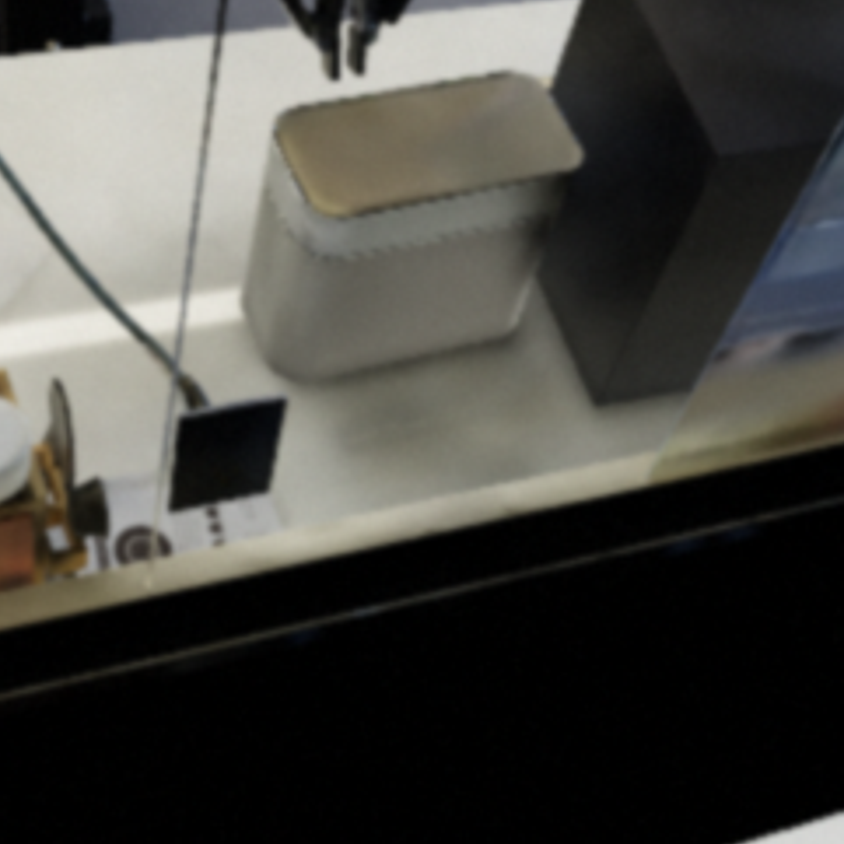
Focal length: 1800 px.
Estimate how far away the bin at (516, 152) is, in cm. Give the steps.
Physical size ≈ 24.6 cm
Opposite edges: (270, 192), (570, 129)
Size in the image = √((570 - 270)² + (192 - 129)²) = 307 px
Depth = focal length × physical size / size in the image = 1800 × 24.6 / 307 = 144.2 cm
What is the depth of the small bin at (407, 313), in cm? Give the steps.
Physical size ≈ 24.1 cm
Opposite edges: (241, 276), (521, 303)
Size in the image = √((521 - 241)² + (303 - 276)²) = 281 px
Depth = focal length × physical size / size in the image = 1800 × 24.1 / 281 = 154.4 cm
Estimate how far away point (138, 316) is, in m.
1.520
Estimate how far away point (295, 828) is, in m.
1.644
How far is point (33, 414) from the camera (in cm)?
144.8
